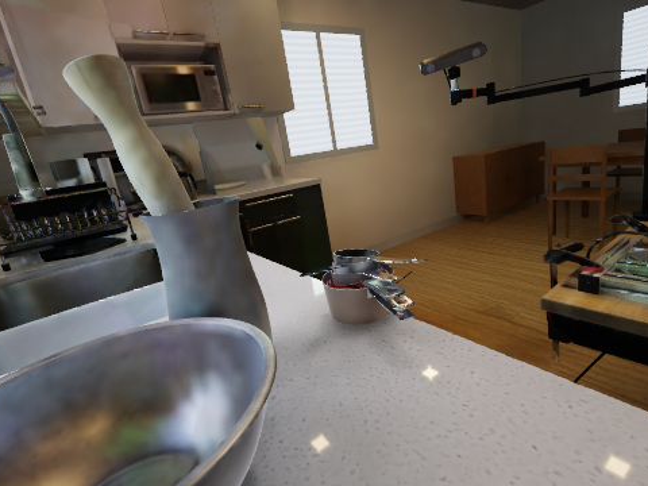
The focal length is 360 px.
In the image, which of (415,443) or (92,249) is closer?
(415,443)

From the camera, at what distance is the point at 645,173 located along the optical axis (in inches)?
37.83

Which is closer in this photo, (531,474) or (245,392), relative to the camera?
(531,474)

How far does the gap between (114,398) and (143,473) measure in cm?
6.2

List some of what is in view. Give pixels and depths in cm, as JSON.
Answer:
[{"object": "dish rack", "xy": [76, 209], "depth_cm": 139.1}, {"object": "small metal measuring cup", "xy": [344, 258], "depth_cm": 39.7}, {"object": "wooden utensil", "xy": [150, 158], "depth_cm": 30.1}, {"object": "grey tapered container", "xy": [234, 292], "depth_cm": 30.6}]

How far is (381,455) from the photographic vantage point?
8.79 inches

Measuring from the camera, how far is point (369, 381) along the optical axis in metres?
0.295

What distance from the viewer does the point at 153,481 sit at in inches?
9.47

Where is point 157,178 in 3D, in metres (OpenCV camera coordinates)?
(-0.134, -0.052, 0.303)

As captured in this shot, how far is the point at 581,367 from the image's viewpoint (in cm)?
151.6

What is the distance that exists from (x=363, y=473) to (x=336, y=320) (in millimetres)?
195

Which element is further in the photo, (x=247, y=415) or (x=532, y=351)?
(x=532, y=351)

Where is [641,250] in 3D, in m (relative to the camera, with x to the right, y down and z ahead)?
(0.703, 0.017, 0.735)

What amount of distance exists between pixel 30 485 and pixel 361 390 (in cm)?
21.8

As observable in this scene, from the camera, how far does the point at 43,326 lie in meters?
0.696

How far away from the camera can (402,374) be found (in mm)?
295

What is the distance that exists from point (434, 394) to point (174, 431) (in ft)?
0.635

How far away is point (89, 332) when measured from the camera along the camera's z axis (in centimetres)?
73.4
